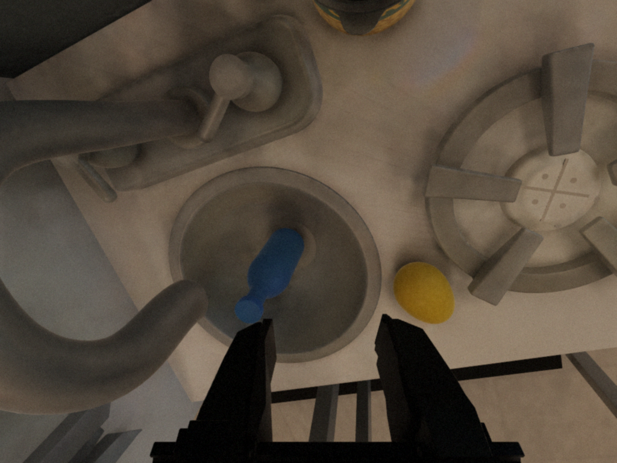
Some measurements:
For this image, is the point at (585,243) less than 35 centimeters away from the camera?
Yes
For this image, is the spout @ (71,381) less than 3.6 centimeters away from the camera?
No
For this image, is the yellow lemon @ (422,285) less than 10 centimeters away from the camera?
No
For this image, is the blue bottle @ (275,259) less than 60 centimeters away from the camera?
Yes
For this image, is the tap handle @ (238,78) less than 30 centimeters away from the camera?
Yes
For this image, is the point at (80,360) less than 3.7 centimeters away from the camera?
No
